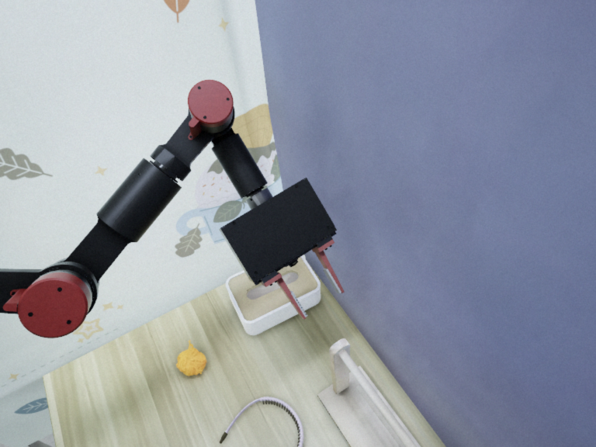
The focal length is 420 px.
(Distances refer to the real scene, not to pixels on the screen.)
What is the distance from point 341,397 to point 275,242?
386mm

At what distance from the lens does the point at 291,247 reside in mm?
582

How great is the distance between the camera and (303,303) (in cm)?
89.5

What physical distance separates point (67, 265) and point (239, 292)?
456 mm

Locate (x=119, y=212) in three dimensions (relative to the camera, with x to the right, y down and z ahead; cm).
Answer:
(-21.3, -1.3, 50.3)

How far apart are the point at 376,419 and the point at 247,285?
1.199 feet

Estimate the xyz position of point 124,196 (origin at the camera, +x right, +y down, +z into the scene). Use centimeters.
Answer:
(-20.9, -3.2, 50.6)

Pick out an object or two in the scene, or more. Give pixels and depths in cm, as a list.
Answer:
- white tissue box [276,317]: 87.9 cm
- lilac headband [292,410]: 77.4 cm
- slotted wooden lid [238,292]: 89.4 cm
- wooden rack [373,428]: 75.3 cm

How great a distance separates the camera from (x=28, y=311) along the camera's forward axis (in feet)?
1.364

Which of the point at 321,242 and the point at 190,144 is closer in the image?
the point at 190,144

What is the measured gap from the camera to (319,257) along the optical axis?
612 millimetres

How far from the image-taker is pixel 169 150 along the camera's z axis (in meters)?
0.537

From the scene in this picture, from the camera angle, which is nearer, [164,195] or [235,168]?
[164,195]

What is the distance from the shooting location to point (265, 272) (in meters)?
0.571

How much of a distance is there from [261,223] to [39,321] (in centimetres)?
27.7

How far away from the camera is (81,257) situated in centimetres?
51.2

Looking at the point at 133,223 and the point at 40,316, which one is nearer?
the point at 40,316

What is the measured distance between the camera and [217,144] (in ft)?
1.872
